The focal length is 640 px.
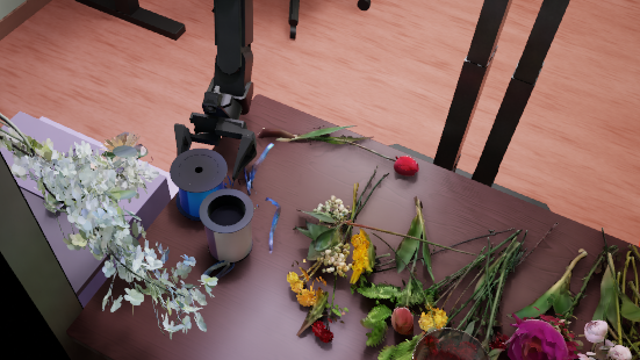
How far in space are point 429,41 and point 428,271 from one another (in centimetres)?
174.7

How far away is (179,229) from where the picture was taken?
3.695 ft

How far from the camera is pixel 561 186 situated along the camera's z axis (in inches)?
87.55

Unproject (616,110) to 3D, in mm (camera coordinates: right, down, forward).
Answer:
(1154, -269, 2469)

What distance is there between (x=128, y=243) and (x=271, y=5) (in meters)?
2.03

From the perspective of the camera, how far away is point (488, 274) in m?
1.08

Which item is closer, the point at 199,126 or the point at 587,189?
the point at 199,126

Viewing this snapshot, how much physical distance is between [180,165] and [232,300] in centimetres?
24.7

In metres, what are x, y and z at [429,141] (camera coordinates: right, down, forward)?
(0.397, -0.141, 2.321)

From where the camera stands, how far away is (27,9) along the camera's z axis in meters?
2.58

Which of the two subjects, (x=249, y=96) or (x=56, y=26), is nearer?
(x=249, y=96)

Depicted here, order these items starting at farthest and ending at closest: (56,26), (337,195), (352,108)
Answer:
(56,26) > (352,108) > (337,195)

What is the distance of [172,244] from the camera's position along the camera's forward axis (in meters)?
1.11

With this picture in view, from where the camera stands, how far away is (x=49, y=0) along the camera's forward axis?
267.2 centimetres

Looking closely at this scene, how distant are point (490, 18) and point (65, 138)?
0.96m

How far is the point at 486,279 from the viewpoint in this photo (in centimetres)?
107.9

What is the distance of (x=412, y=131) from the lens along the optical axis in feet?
7.69
